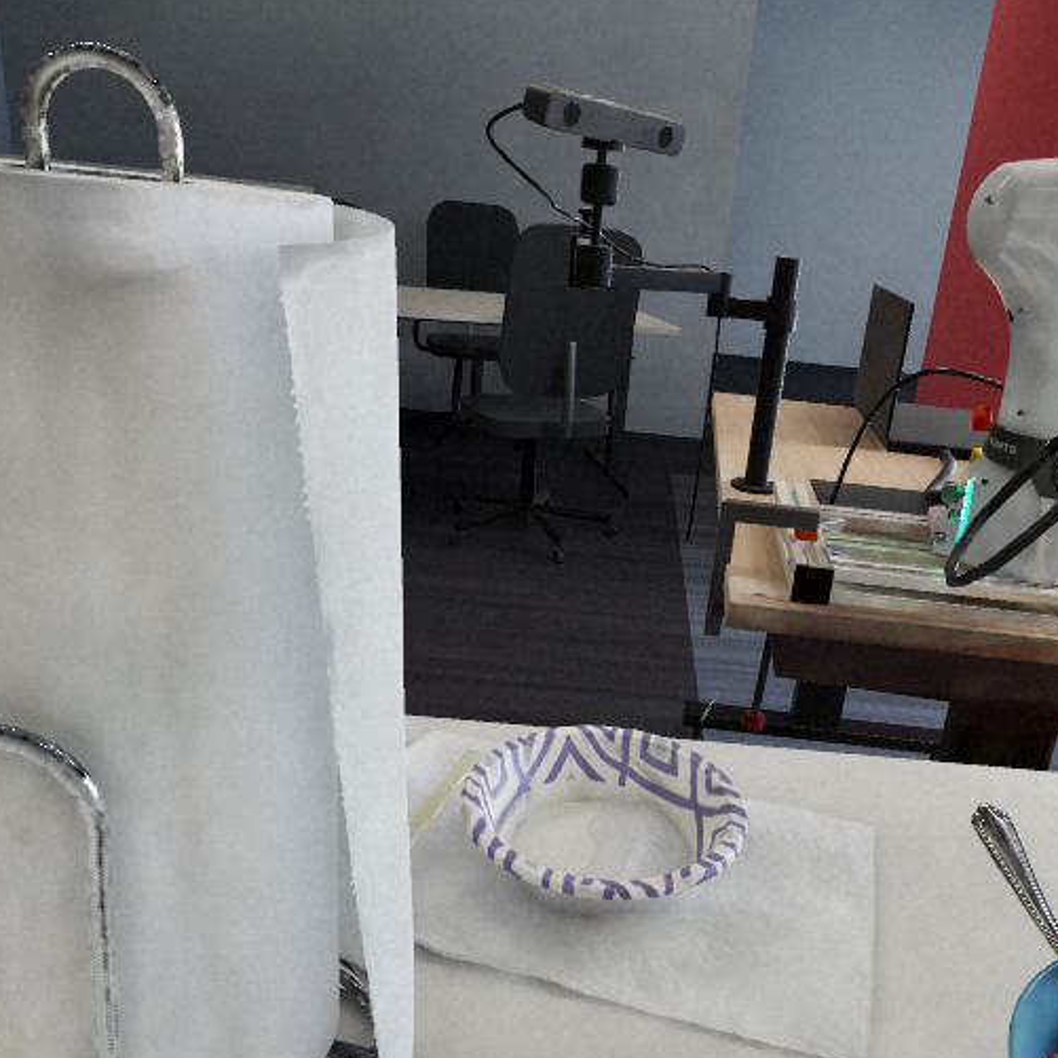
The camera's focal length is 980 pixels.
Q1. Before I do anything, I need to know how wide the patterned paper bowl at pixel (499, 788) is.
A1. It measures about 14.6 centimetres.

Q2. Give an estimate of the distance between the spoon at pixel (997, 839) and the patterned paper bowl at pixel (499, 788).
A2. It comes to 25.6 centimetres.

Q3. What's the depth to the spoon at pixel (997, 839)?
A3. The depth is 41.9 centimetres.

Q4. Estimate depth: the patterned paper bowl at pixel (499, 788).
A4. Maybe 53.0 centimetres.

